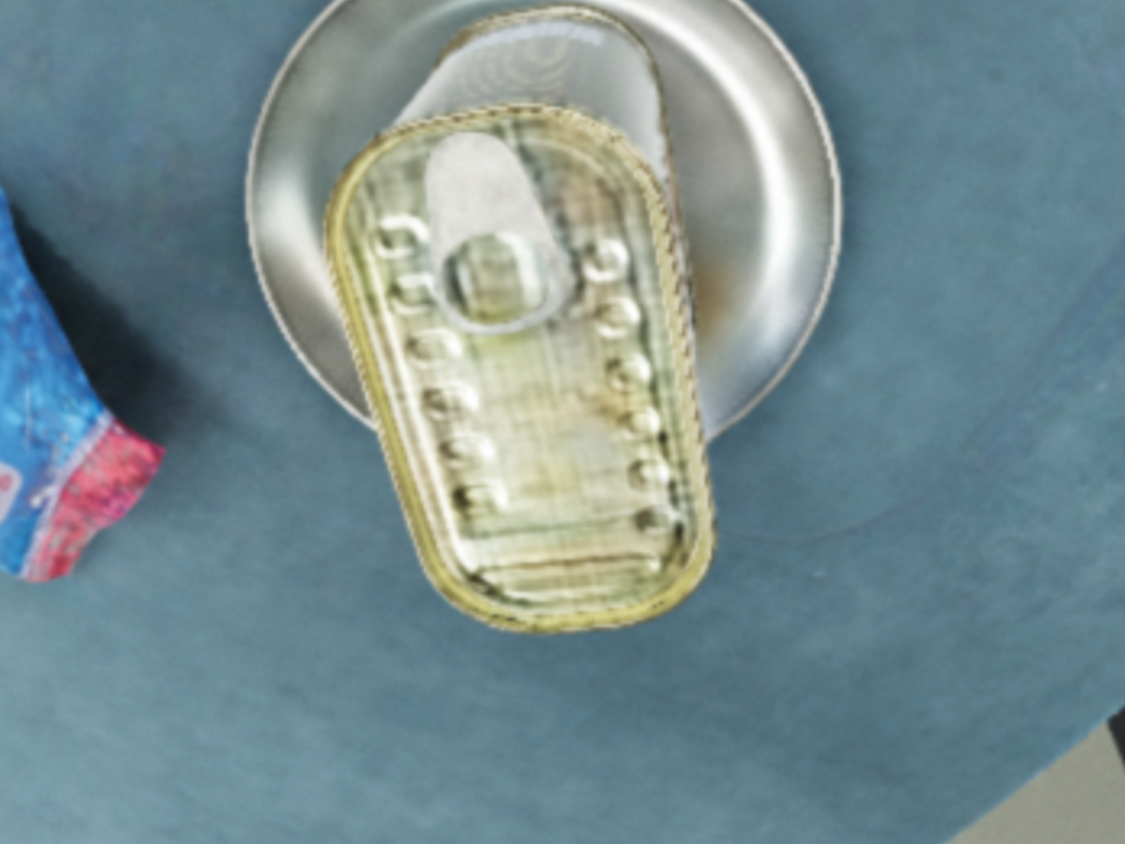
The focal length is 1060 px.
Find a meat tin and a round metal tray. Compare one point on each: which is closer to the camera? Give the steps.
Meat tin: at (538, 308), depth ≈ 16.3 cm
Round metal tray: at (758, 247), depth ≈ 25.2 cm
Depths: 16.3 < 25.2
Closer to the camera: meat tin
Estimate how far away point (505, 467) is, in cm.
18.1
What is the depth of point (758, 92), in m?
0.23
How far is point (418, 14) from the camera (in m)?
0.23
